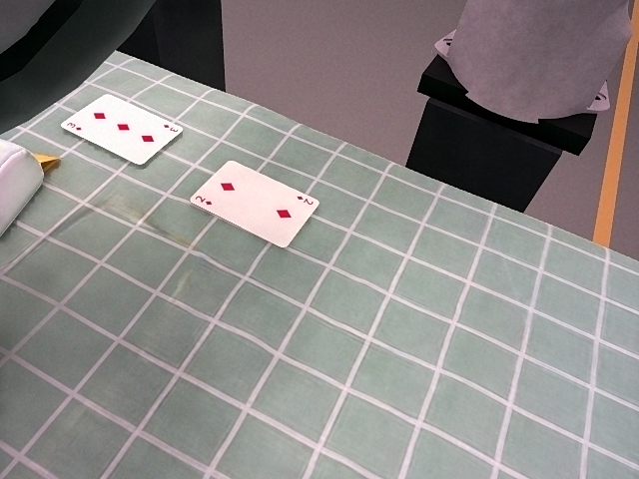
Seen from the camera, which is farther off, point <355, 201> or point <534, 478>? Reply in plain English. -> My answer is point <355, 201>.
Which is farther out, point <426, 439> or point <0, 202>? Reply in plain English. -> That's point <0, 202>.
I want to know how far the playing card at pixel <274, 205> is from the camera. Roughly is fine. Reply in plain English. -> Maybe 38 cm.
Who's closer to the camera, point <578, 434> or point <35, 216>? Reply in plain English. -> Should be point <578, 434>.
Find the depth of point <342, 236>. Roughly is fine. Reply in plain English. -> Roughly 37 cm.
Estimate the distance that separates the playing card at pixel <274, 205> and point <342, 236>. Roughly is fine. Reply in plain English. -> ~6 cm
